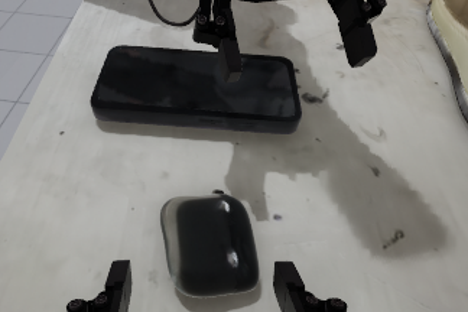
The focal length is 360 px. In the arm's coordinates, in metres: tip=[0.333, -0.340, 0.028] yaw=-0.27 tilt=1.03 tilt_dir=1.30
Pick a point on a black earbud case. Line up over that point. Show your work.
Black earbud case: pixel (223, 257)
Spot straight below the gripper: (201, 283)
Error right in the image ≈ 0.012 m
Error up in the image ≈ 0.014 m
Image right, in the arm's axes = (cos(yaw), sin(yaw)) = (cos(-0.27), sin(-0.27)) = (0.964, -0.267)
Image up, in the arm's axes = (-sin(yaw), cos(yaw)) = (0.267, 0.964)
Move = error right × image right + error up × image up = 0.012 × (0.964, -0.267) + 0.014 × (0.267, 0.964) = (0.015, 0.010) m
New position = tip + move = (0.333, -0.340) + (0.015, 0.010) = (0.348, -0.330) m
Length of the move = √(0.015² + 0.010²) = 0.018 m
Lined up to begin with (within 0.02 m)? 0.018 < 0.02, so yes
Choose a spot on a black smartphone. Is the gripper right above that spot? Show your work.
Black smartphone: pixel (260, 98)
Spot straight below the gripper: (201, 283)
Error right in the image ≈ 0.051 m
Error up in the image ≈ 0.142 m
Image right, in the arm's axes = (cos(yaw), sin(yaw)) = (cos(-0.27), sin(-0.27)) = (0.964, -0.267)
Image up, in the arm's axes = (-sin(yaw), cos(yaw)) = (0.267, 0.964)
Move = error right × image right + error up × image up = 0.051 × (0.964, -0.267) + 0.142 × (0.267, 0.964) = (0.087, 0.123) m
New position = tip + move = (0.333, -0.340) + (0.087, 0.123) = (0.420, -0.217) m
Length of the move = √(0.087² + 0.123²) = 0.151 m
Lined up (within 0.02 m)? 0.151 ≥ 0.02, so no
